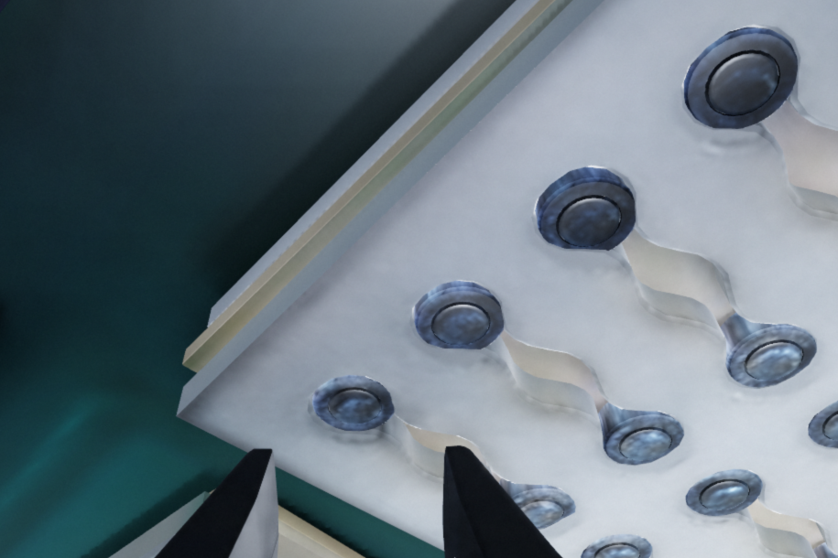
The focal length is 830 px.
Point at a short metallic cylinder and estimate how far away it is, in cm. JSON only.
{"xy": [360, 413], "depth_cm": 12.1}
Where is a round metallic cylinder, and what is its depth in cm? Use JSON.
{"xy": [614, 554], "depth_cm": 14.1}
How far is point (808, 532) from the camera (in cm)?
14.9
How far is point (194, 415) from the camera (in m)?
0.121
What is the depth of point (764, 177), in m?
0.097
